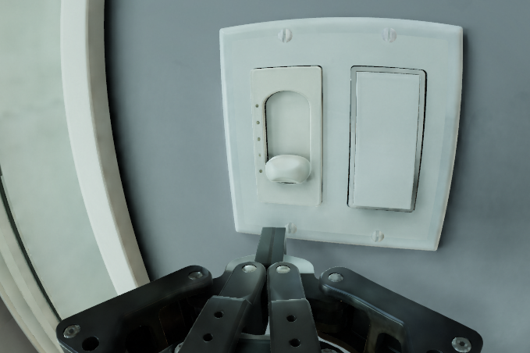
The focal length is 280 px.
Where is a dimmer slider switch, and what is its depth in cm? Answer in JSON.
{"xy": [300, 164], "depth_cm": 12.9}
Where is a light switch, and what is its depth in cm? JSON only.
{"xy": [385, 121], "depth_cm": 11.6}
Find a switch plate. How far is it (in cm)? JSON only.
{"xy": [307, 107], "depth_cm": 12.5}
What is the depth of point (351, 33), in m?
0.106
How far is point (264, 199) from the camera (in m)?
0.146
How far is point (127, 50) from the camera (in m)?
0.136
